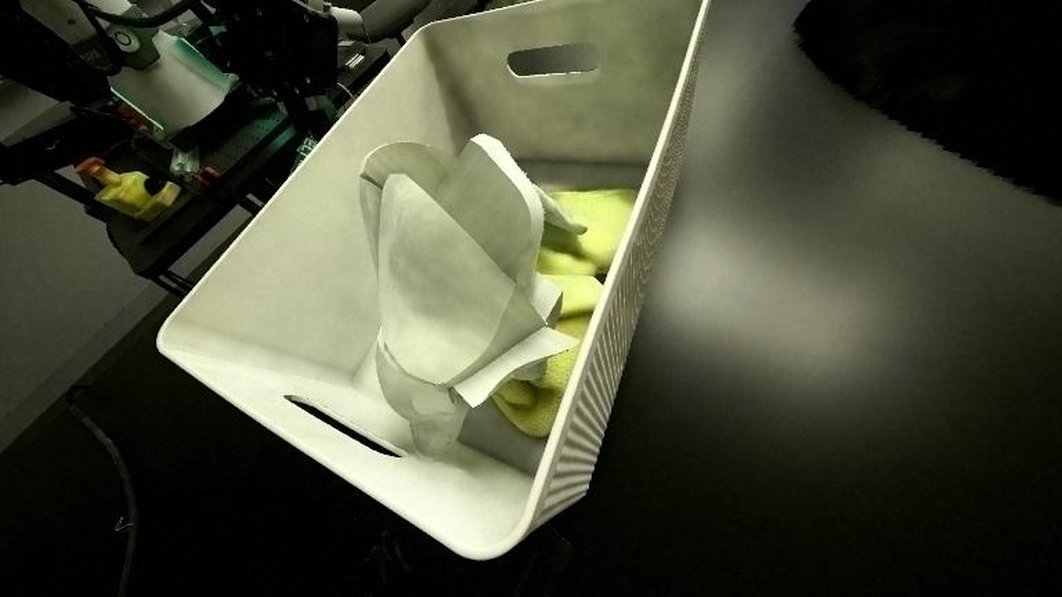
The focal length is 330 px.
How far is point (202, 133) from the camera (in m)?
0.622
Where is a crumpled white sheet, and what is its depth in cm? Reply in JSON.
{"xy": [441, 329], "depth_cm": 17.5}
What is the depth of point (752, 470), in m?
0.231
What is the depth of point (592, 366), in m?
0.146
